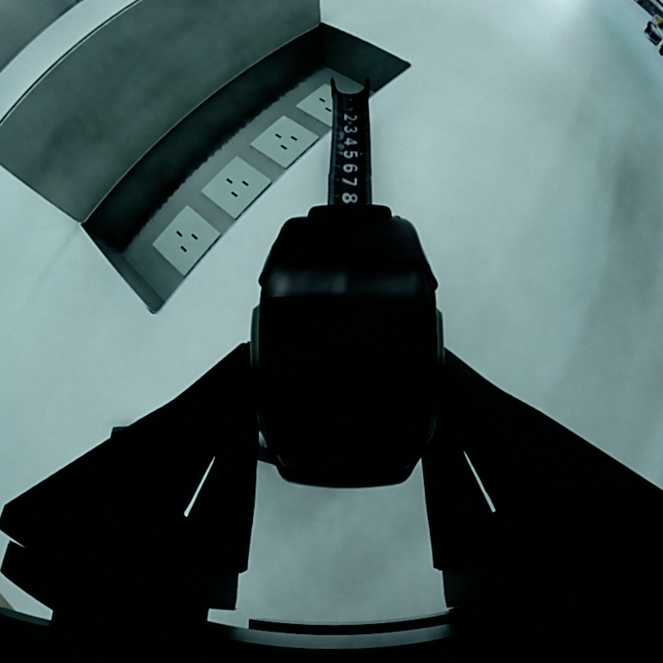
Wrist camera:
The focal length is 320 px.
The lateral move that lines the hand up with the rectangular panel at <185, 19> is 4.1 inches left.
The along-axis distance from the fingertips to the rectangular panel at <185, 19> works out to 6.4 inches.
